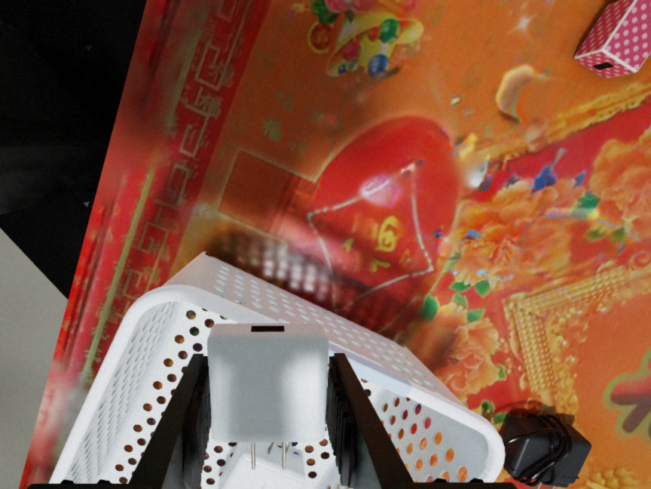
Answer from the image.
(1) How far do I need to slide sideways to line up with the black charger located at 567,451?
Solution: Right 23.6 cm
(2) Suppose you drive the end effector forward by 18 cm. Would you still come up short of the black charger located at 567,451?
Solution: No
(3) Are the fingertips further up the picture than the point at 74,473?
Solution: Yes
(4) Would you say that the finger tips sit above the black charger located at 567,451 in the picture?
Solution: Yes
